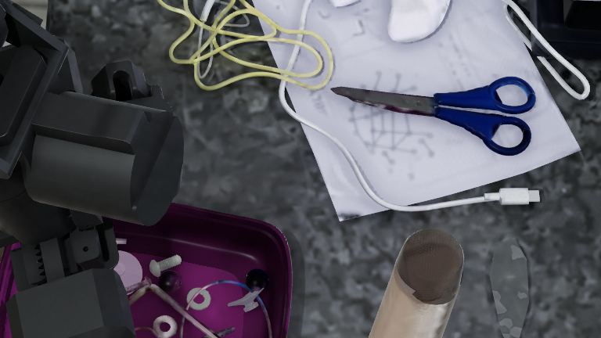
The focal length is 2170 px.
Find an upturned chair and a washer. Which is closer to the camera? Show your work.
Upturned chair: pixel (425, 269), depth ≈ 75.2 cm
Washer: pixel (167, 319), depth ≈ 128.2 cm
Depths: 75.2 < 128.2
Closer: upturned chair
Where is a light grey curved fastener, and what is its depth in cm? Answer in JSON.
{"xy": [248, 303], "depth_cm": 128.4}
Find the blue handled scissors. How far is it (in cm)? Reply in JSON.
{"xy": [420, 106], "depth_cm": 135.9}
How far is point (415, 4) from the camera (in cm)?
137.8
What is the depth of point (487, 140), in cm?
135.4
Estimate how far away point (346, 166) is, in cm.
134.1
